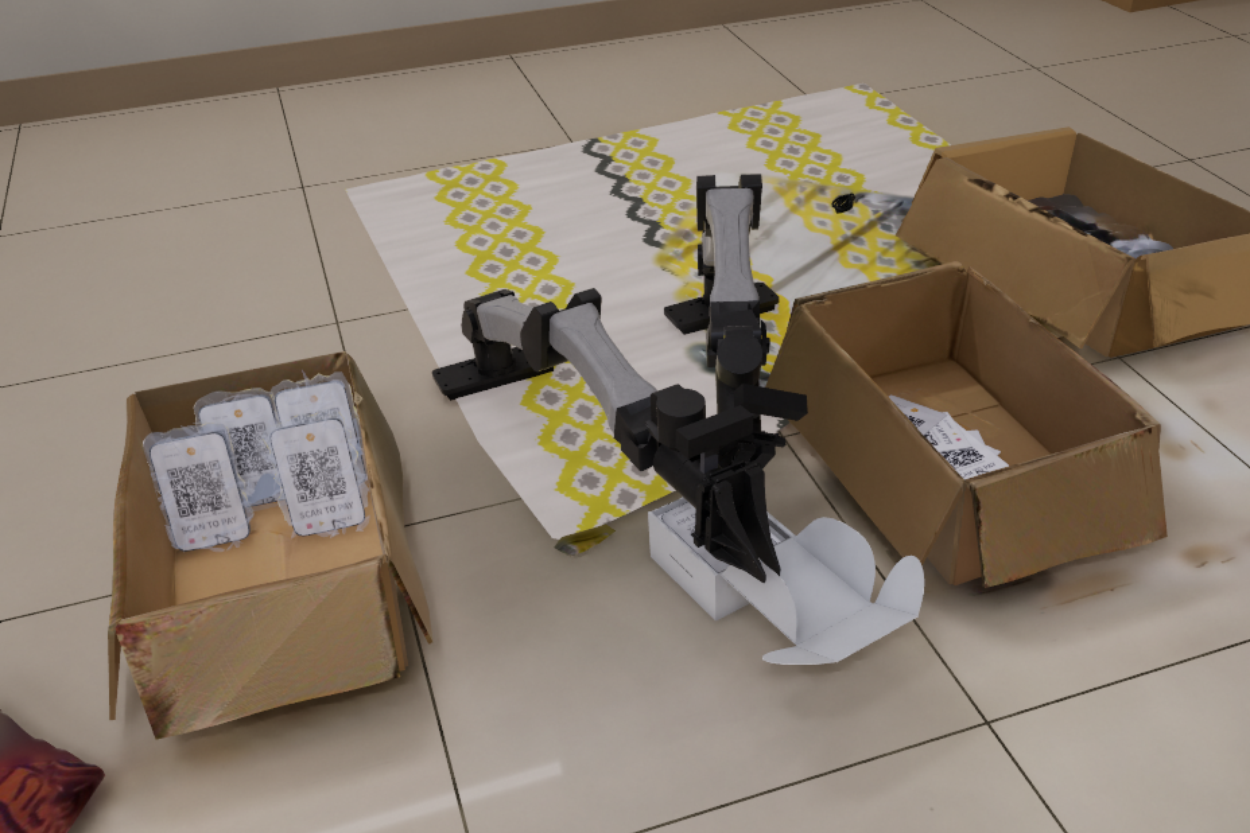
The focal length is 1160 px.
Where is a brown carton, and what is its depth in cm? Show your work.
Position in the image: (267, 633)
Endpoints: (113, 572), (403, 515)
Size in pixels = sqrt((403 - 113)**2 + (572 - 515)**2) = 296 px
True size ~ 33.3 cm
Distance from the camera = focal length * true size / size in pixels = 1160 * 33.3 / 296 = 130.5 cm
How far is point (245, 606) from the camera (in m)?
1.269
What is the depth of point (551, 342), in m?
1.540
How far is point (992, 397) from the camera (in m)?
1.827
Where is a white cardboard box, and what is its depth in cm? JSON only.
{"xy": [816, 599], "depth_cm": 139.1}
